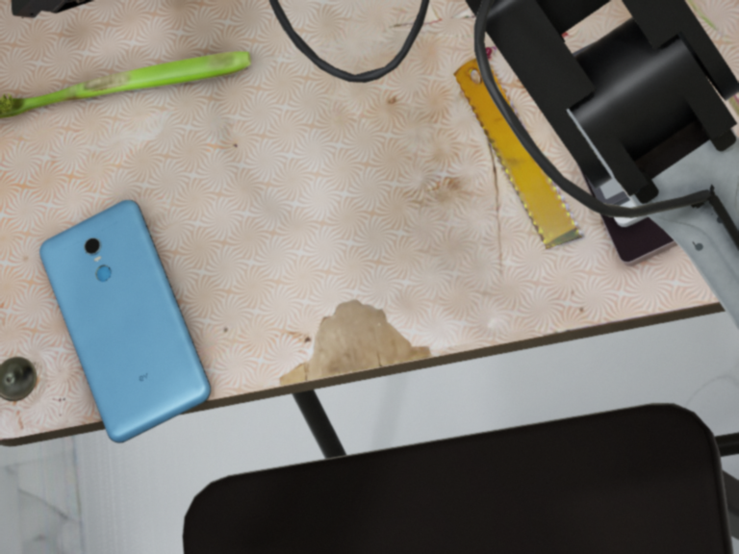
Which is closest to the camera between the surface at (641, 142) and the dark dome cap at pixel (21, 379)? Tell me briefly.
Closer: the surface at (641, 142)
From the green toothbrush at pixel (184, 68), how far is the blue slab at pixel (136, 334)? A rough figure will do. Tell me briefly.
Close to 0.2 m.
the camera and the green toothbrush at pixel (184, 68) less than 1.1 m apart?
no
